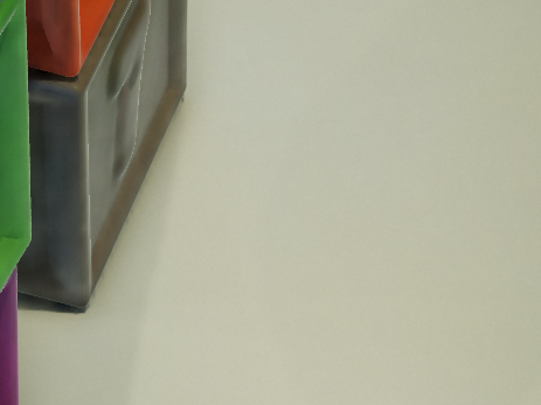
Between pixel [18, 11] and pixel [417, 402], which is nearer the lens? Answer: pixel [18, 11]
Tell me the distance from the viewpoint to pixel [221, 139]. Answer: 59 centimeters
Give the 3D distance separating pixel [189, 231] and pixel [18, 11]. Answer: 12 centimeters
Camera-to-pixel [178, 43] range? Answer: 58 centimeters
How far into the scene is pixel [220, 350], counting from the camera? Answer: 56 centimeters
